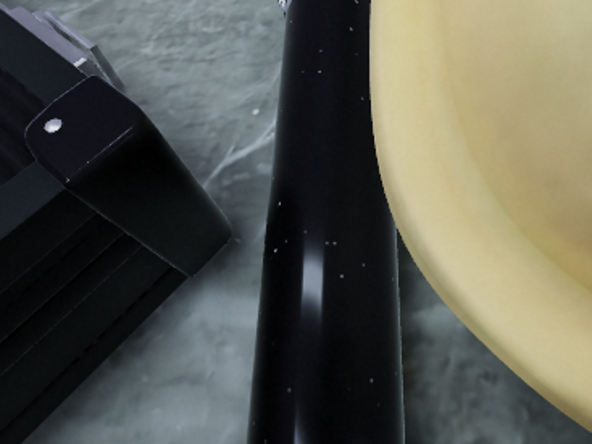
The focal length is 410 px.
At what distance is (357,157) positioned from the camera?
114mm

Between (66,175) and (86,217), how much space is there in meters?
0.01

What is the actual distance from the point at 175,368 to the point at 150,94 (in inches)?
4.57

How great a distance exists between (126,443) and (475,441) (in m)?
0.10

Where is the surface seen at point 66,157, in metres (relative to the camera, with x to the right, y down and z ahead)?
(-0.047, -0.014, 0.099)

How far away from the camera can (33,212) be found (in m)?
0.10

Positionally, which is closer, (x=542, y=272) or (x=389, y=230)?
(x=542, y=272)

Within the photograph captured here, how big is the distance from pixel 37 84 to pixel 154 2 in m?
0.13

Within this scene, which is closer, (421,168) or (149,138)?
(421,168)

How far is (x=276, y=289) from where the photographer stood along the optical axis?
4.18 inches

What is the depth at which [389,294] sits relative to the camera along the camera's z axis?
10.5 cm

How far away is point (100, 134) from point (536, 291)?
92mm

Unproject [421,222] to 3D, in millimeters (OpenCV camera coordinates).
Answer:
(19, 0, 58)

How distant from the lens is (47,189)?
97mm

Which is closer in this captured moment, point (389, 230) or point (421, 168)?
point (421, 168)

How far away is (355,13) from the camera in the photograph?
0.442ft

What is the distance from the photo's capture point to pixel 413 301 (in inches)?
5.27

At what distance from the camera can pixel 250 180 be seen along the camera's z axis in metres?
0.17

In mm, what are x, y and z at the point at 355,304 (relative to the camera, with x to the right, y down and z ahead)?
(15, 20, 99)

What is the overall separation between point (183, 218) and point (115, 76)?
5.1cm

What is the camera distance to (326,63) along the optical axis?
0.13 metres
